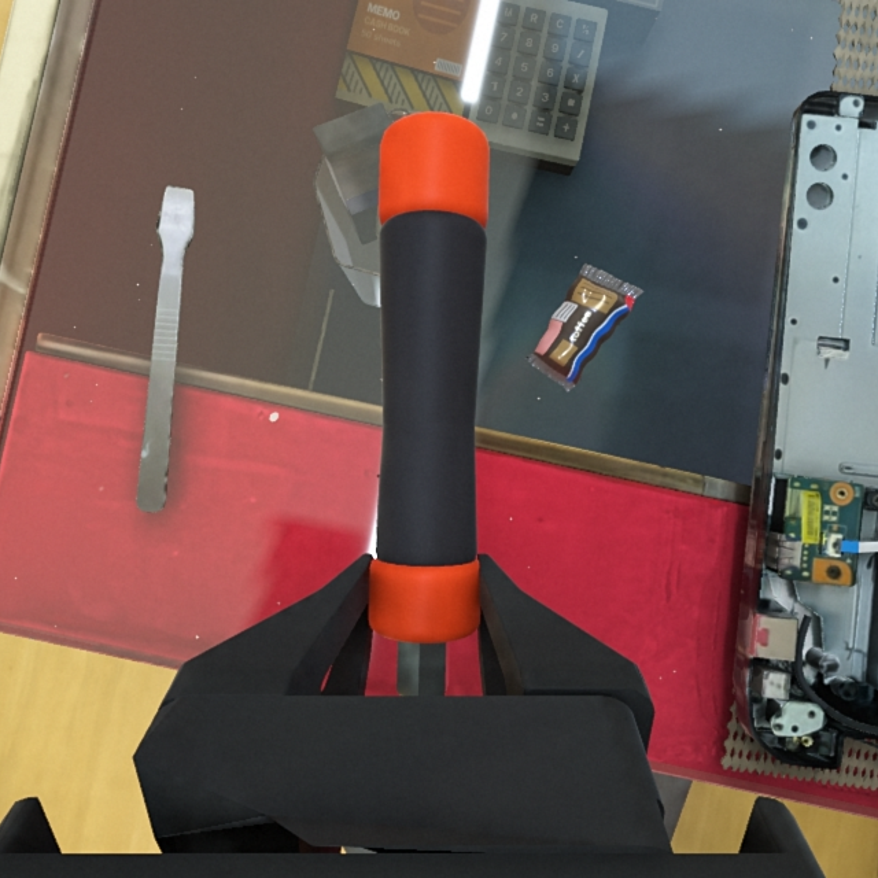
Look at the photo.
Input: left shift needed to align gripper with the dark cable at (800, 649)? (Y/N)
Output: N
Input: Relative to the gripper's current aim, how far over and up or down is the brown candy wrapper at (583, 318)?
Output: 55 mm to the right and 52 mm up
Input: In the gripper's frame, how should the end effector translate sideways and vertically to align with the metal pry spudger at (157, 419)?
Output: 102 mm to the left and 17 mm up
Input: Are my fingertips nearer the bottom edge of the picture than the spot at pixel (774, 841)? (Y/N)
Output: N
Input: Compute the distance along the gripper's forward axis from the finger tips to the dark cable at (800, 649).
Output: around 27 mm
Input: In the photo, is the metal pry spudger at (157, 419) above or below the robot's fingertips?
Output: above
